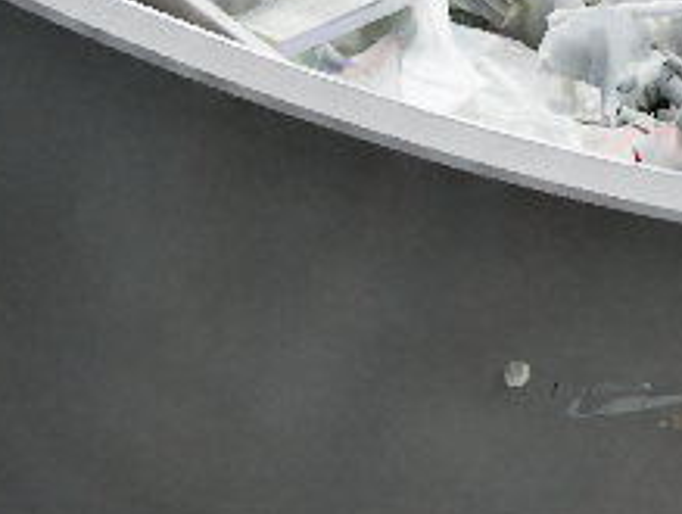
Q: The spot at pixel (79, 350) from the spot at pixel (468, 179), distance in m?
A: roughly 0.052 m
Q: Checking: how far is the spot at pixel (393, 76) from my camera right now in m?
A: About 0.381 m from the camera.
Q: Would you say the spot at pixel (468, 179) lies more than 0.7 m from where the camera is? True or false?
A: false
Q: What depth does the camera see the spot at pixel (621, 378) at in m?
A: 0.357 m.
